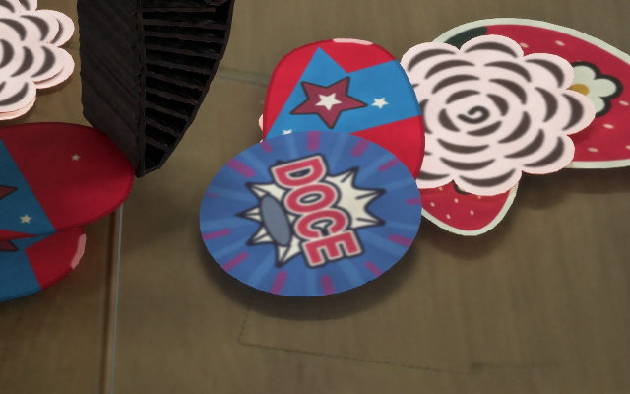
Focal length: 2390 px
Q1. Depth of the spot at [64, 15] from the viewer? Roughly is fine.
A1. 24 inches

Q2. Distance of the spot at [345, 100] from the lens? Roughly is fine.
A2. 22 inches

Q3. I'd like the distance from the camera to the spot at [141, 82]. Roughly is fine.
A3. 20 inches

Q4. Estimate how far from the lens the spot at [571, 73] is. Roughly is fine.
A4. 22 inches

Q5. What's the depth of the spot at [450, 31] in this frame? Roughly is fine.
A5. 23 inches

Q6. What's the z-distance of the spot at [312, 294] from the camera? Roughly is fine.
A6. 21 inches

